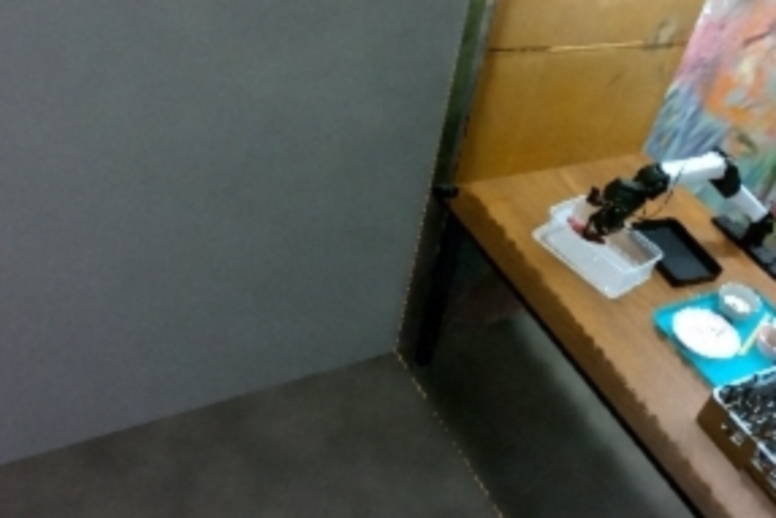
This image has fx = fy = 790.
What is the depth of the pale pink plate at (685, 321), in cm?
208.5
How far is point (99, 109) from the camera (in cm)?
175.8
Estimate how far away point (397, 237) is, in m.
2.535
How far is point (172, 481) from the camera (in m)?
2.357
